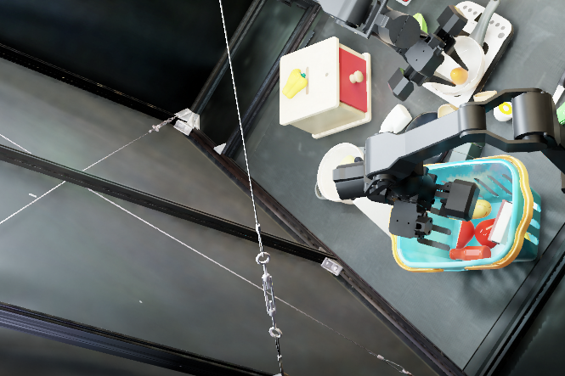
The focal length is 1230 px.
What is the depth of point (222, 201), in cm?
240.6
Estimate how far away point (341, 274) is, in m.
2.366
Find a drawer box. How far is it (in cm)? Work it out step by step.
Position in the image: (335, 106)
Endpoints: (325, 39), (325, 135)
Apparent span = 135 − 39 = 96 px
Real span ≈ 20.2 cm
Distance from the camera = focal length × real span / apparent span = 1230 × 20.2 / 96 = 258.8 cm
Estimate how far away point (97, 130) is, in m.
2.374
